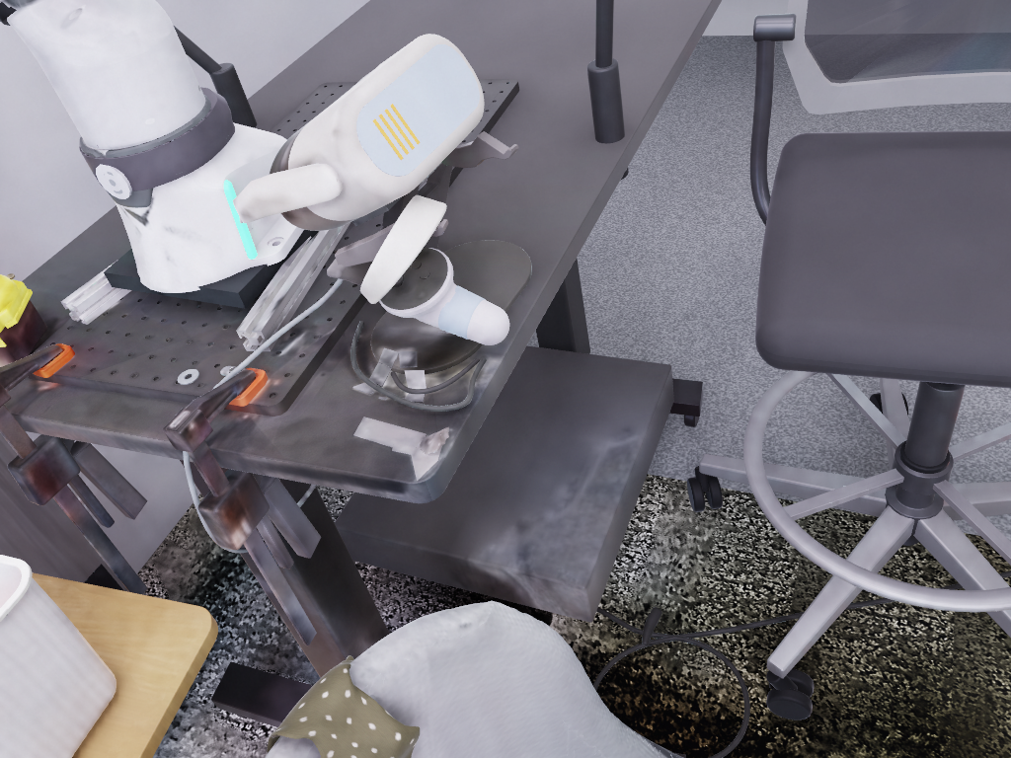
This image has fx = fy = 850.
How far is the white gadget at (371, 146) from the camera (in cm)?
68.0
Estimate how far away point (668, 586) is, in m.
1.480
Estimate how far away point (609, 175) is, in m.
0.908
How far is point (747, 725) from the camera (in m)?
1.284
